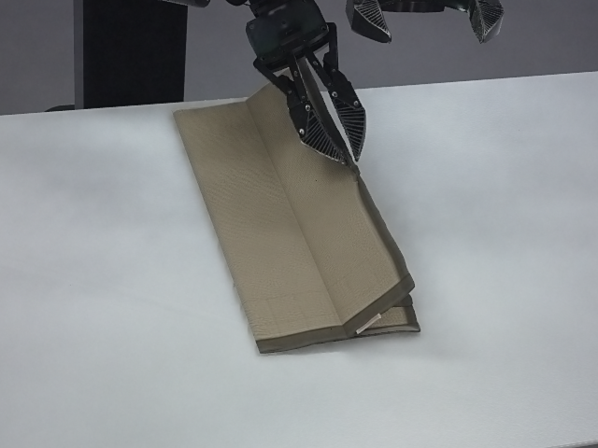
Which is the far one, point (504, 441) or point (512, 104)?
That's point (512, 104).

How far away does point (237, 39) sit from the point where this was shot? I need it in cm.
326 centimetres, roughly.

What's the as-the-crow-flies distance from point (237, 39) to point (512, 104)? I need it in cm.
Just about 166 centimetres.

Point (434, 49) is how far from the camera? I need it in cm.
331 centimetres.

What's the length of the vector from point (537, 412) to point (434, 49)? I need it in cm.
My estimate is 213 centimetres.

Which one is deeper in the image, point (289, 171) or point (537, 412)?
Point (289, 171) is the farther one.

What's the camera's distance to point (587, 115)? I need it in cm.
168 centimetres.

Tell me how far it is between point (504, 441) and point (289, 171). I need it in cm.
Around 40 centimetres, point to point.

